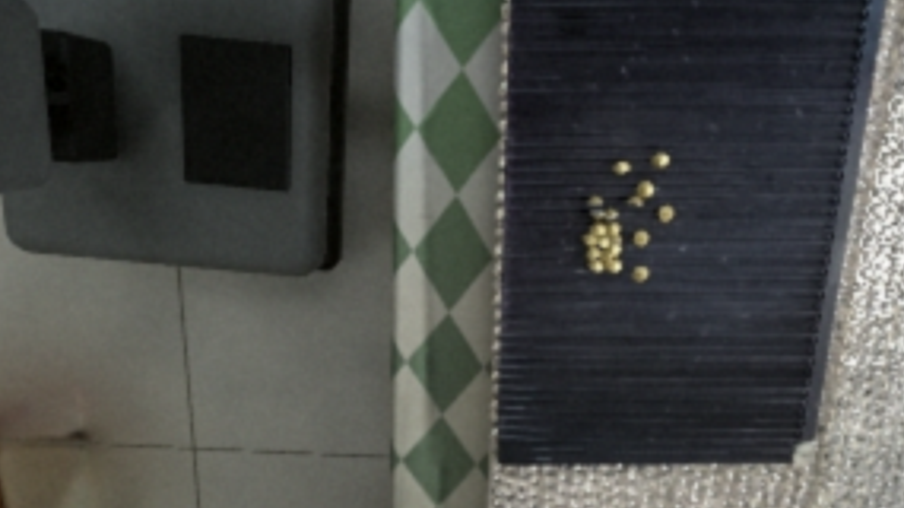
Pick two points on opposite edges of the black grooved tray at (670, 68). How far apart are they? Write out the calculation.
Real span: about 14.1 cm
Edges: (504, 220), (849, 230)
Span in pixels = sqrt((849 - 504)^2 + (230 - 220)^2) = 345 px
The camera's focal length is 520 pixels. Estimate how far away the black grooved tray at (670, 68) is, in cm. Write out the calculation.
Distance from the camera = focal length * real span / span in pixels = 520 * 14.1 / 345 = 21.3 cm
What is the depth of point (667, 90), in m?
0.201
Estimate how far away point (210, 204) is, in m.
0.762
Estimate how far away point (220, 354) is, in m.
1.028
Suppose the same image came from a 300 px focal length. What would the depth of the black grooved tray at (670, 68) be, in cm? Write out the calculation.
Distance from the camera = focal length * real span / span in pixels = 300 * 14.1 / 345 = 12.3 cm
